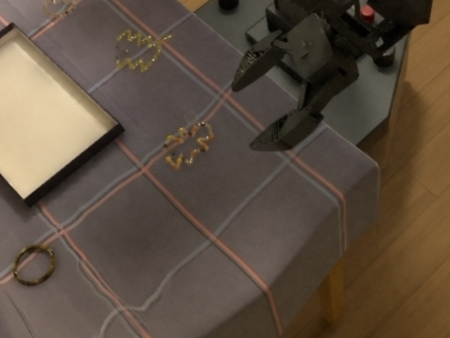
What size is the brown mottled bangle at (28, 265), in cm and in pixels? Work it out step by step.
True size ≈ 6.4 cm
Opposite edges: (13, 265), (55, 265)
Apparent size = 55 - 13 = 42 px
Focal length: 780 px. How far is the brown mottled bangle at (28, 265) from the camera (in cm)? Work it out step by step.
Depth = focal length × true size / apparent size = 780 × 6.4 / 42 = 118.9 cm
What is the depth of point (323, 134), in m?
1.240
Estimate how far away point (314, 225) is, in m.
1.157
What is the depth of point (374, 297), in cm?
186.8
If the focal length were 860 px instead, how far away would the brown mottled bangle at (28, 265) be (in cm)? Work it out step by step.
Depth = focal length × true size / apparent size = 860 × 6.4 / 42 = 131.0 cm
